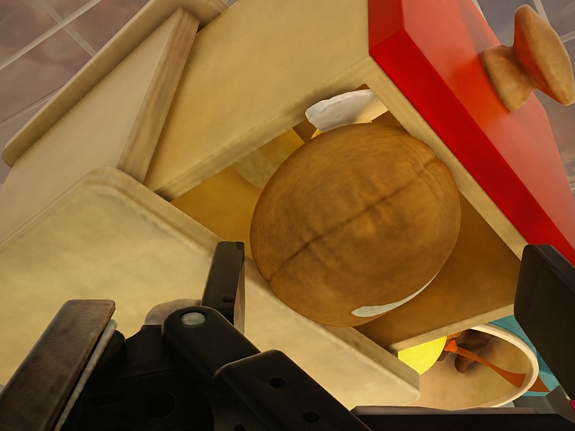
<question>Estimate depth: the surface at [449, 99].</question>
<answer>~0.146 m</answer>
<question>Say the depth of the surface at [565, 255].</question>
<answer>~0.184 m</answer>
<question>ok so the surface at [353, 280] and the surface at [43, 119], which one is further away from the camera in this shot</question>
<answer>the surface at [43, 119]</answer>
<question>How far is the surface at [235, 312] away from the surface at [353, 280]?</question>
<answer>~0.034 m</answer>
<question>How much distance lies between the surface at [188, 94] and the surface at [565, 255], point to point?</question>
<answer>~0.127 m</answer>
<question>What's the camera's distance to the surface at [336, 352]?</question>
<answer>~0.212 m</answer>
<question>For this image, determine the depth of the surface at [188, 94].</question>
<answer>~0.204 m</answer>
